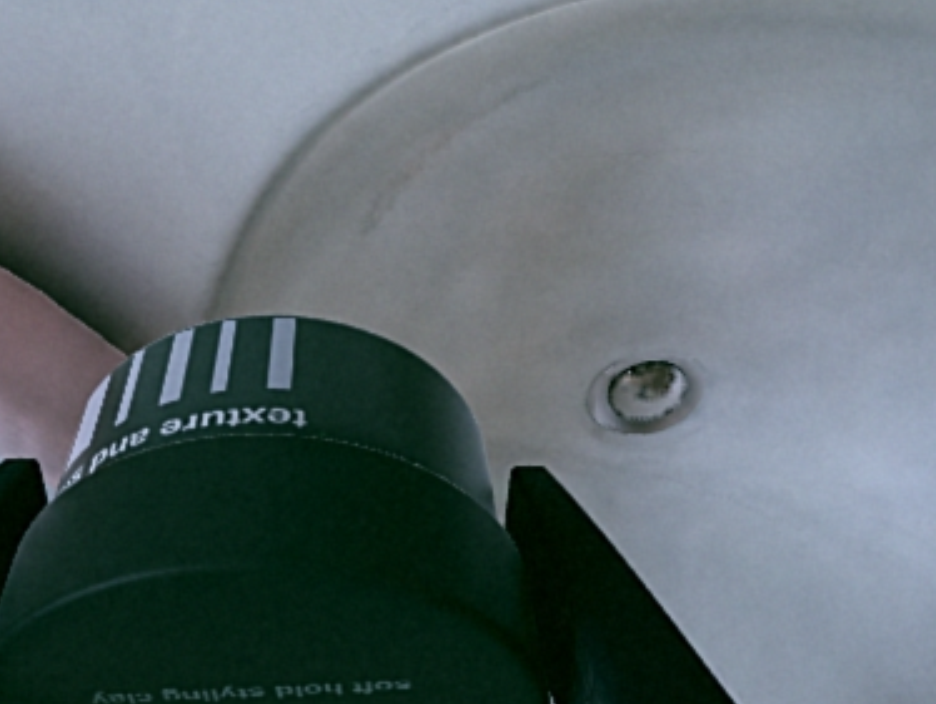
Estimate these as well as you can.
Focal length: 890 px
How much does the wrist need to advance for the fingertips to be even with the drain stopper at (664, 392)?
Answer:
227mm.
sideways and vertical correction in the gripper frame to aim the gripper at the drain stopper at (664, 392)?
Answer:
Move the gripper 155mm right and 140mm down.
